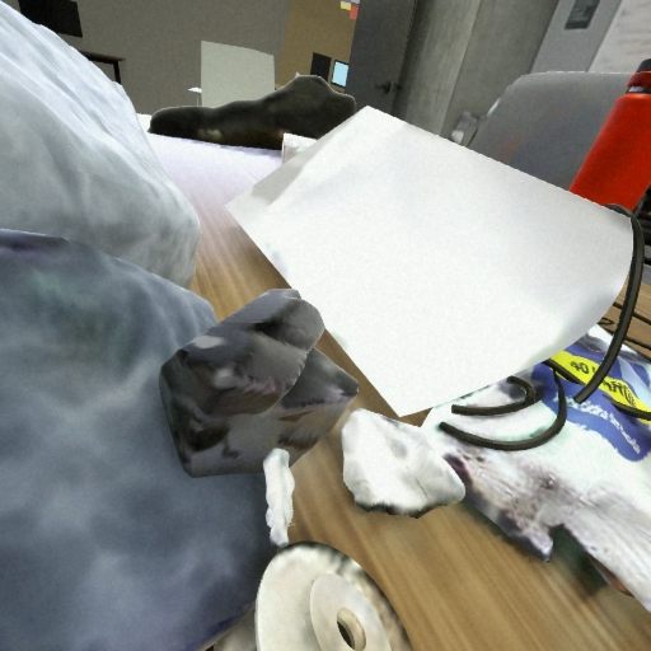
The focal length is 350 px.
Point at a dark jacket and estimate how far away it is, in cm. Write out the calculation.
Location: (307, 118)
Edge pixels: (183, 138), (353, 97)
Size in the image = √((353 − 183)² + (138 − 97)²) = 175 px
True size ≈ 44.5 cm
Distance = focal length × true size ÷ size in the image = 350 × 44.5 ÷ 175 = 89.0 cm
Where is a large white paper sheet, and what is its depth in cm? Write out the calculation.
Location: (421, 315)
Edge pixels: (329, 332), (522, 172)
Size in the image = √((522 − 329)² + (332 − 172)²) = 251 px
True size ≈ 17.7 cm
Distance = focal length × true size ÷ size in the image = 350 × 17.7 ÷ 251 = 24.7 cm
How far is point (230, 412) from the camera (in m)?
0.109
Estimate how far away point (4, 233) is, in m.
0.096
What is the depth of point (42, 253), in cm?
10.0
